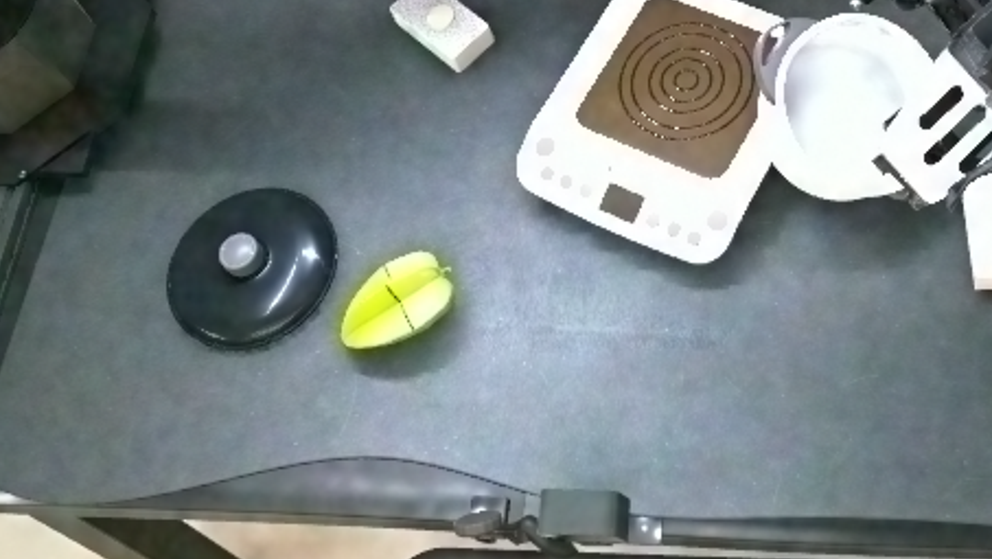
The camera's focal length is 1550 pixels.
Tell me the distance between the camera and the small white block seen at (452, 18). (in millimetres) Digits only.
1090
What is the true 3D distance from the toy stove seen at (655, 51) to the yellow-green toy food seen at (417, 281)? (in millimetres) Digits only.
218
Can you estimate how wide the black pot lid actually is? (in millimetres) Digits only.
115
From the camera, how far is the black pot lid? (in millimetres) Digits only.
1018
